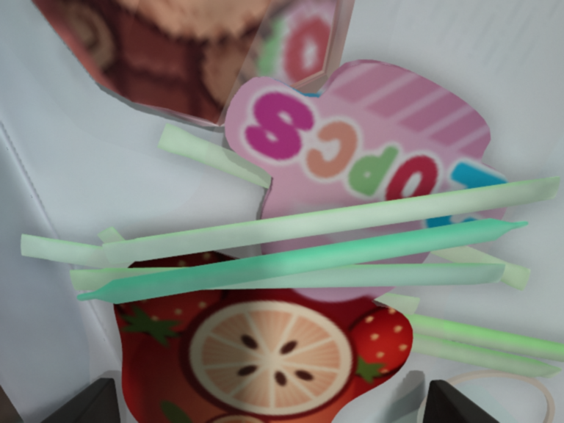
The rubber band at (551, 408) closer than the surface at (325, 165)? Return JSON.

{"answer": false}

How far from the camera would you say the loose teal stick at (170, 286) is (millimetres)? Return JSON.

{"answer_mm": 83}

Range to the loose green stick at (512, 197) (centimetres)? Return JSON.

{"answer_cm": 8.4}

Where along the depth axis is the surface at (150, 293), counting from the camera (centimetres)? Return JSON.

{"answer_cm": 8.3}

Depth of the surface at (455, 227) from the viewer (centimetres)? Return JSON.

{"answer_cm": 8.8}

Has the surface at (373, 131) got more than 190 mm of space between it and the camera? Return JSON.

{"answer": false}

